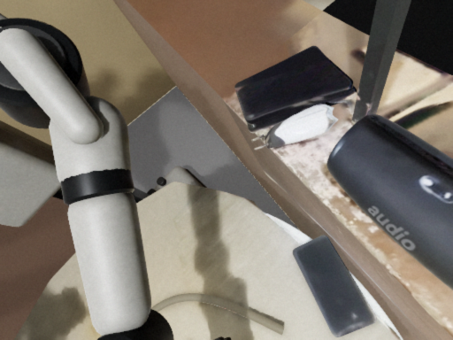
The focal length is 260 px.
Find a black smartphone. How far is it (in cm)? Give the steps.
Position in the image: (318, 274)
Edges: (313, 296), (352, 277)
Size in pixels = sqrt((352 - 313)**2 + (296 - 277)**2) = 43 px
Actual size ~ 7.0 cm
Depth = focal length * actual size / size in pixels = 260 * 7.0 / 43 = 42.3 cm
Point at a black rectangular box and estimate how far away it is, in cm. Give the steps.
Position in the image: (267, 99)
Edges: (239, 100), (337, 67)
Size in pixels = sqrt((337 - 239)**2 + (100 - 67)**2) = 103 px
Actual size ~ 16.0 cm
Depth = focal length * actual size / size in pixels = 260 * 16.0 / 103 = 40.4 cm
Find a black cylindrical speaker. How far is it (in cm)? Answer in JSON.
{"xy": [401, 200], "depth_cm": 24.6}
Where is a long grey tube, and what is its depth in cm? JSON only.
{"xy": [241, 310], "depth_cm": 45.0}
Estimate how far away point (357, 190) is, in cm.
28.1
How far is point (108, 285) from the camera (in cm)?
22.3
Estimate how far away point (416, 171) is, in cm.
24.3
